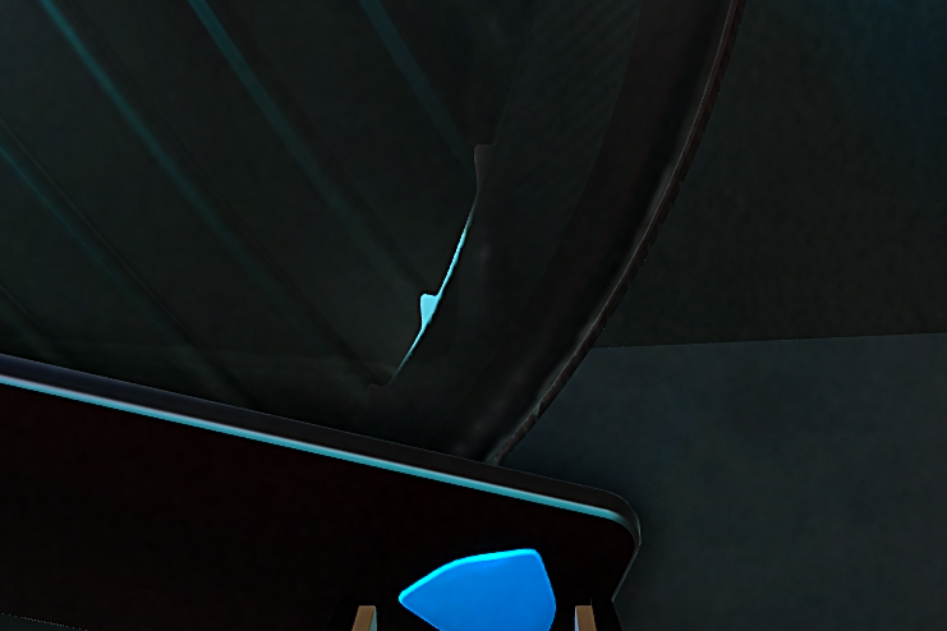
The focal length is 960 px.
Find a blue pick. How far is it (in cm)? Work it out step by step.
Position in the image: (506, 616)
Endpoints: (423, 577), (555, 610)
Span in pixels = sqrt((555 - 423)^2 + (610 - 577)^2) = 136 px
Actual span ≈ 2.6 cm
Depth = focal length * actual span / span in pixels = 960 * 2.6 / 136 = 18.4 cm
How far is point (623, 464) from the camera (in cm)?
17.6
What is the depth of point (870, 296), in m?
0.153
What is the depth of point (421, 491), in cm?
17.1
